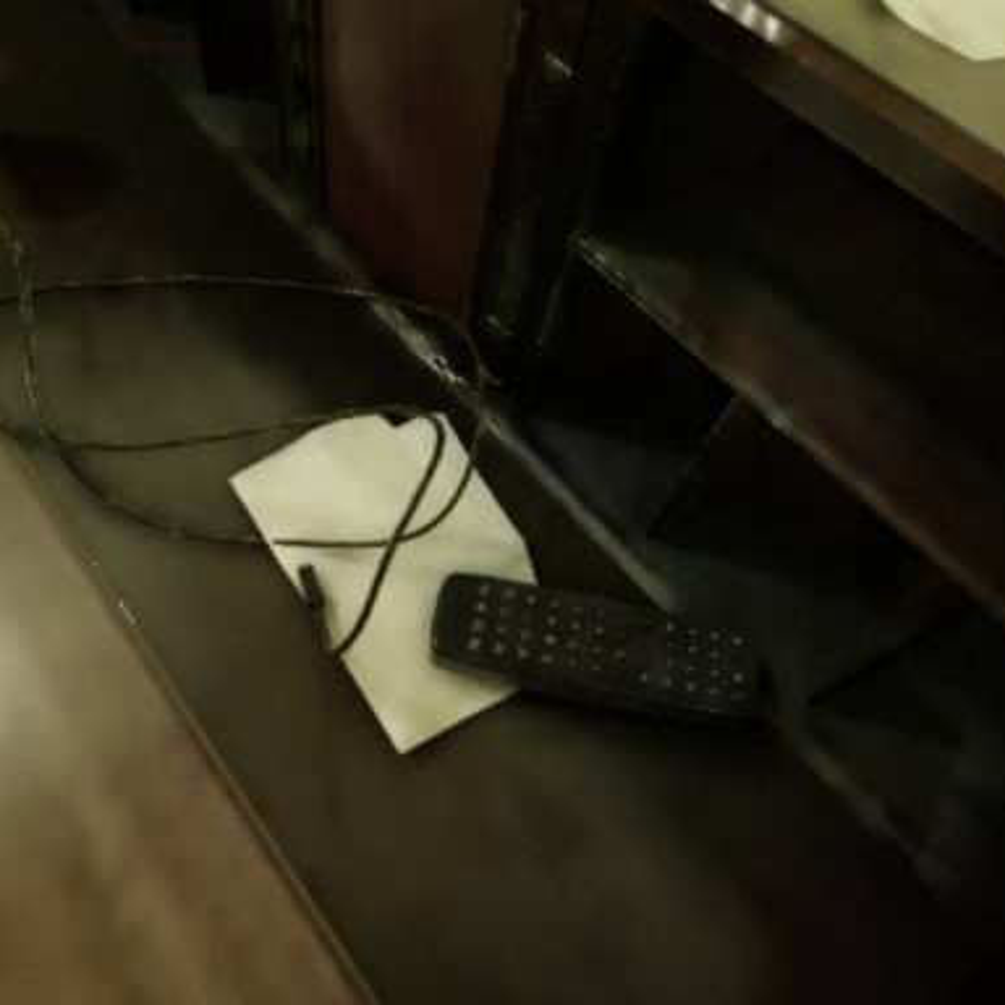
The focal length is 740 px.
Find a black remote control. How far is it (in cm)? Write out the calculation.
Position in the image: (595, 650)
Endpoints: (432, 617), (758, 682)
Apparent size = √((758 - 432)² + (682 - 617)²) = 332 px
Actual size ≈ 16.1 cm
Distance = focal length · actual size / apparent size = 740 · 16.1 / 332 = 35.9 cm
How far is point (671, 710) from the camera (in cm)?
35.3
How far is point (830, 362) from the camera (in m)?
0.327
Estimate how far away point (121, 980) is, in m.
0.280
